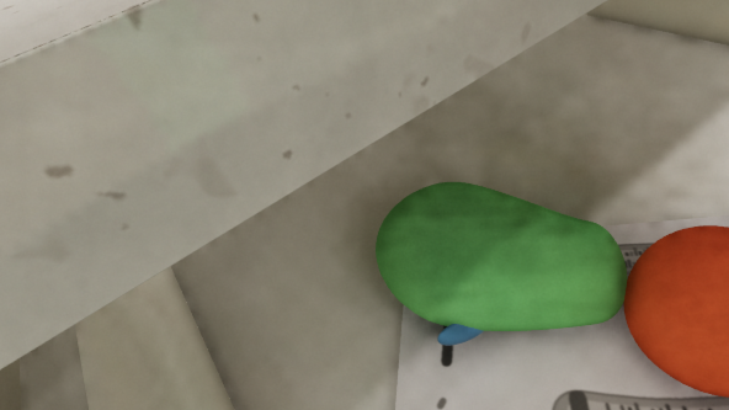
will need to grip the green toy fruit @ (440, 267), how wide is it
around 5.4 cm
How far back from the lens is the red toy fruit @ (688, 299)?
around 12.9 cm
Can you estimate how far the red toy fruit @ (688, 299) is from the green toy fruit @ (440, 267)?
around 7.7 cm
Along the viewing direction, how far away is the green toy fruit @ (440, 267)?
around 15.2 cm
